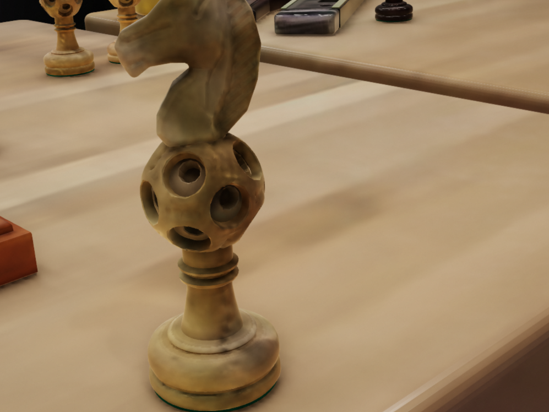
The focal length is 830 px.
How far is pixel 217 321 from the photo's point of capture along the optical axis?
0.588 feet

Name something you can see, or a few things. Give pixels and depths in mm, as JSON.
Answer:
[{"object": "black spirit level", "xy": [300, 16], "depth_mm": 579}]

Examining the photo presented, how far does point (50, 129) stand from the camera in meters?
0.391

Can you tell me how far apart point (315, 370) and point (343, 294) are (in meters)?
0.038

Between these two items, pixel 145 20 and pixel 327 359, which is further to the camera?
pixel 327 359

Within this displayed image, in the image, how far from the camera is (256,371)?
17.8 cm

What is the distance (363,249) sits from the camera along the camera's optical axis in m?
0.252

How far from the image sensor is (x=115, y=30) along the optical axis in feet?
2.253

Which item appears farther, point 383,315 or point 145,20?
point 383,315

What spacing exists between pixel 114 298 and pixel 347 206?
0.093m

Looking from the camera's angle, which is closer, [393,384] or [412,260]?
[393,384]

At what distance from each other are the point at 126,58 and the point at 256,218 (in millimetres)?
125

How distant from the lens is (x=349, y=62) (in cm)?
50.2

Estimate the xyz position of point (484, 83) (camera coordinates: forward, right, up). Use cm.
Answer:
(43.6, 10.9, 6.4)

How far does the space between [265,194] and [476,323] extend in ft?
0.361

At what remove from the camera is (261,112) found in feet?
1.323

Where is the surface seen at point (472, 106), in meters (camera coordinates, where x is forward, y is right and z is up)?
(0.399, 0.094, 0.048)

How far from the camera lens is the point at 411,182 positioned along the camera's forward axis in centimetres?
30.5
